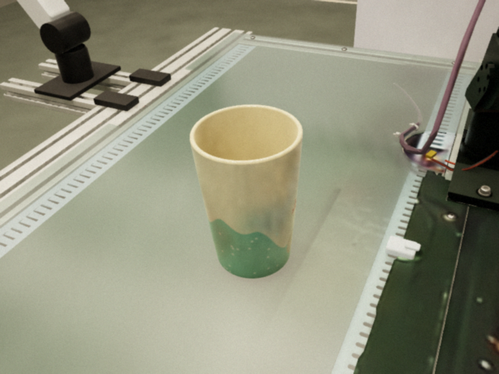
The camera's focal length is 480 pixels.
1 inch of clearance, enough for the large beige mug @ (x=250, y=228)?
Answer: no
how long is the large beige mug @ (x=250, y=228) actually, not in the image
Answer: ~6.2 inches
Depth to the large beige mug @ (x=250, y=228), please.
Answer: ~15.7 inches
